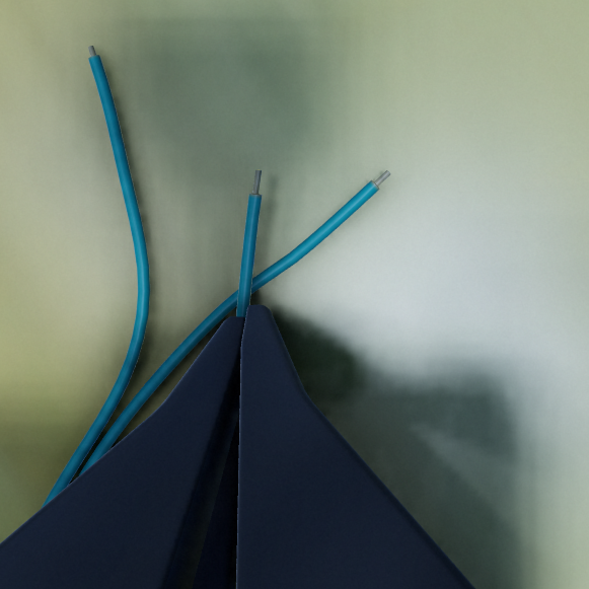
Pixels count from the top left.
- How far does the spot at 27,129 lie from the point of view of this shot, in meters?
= 0.128
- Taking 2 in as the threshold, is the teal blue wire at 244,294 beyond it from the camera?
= yes
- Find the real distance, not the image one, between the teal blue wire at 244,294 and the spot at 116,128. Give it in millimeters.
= 36
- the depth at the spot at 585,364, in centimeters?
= 12.2
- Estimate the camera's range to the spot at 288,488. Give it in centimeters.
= 6.6
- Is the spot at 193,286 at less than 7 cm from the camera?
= no
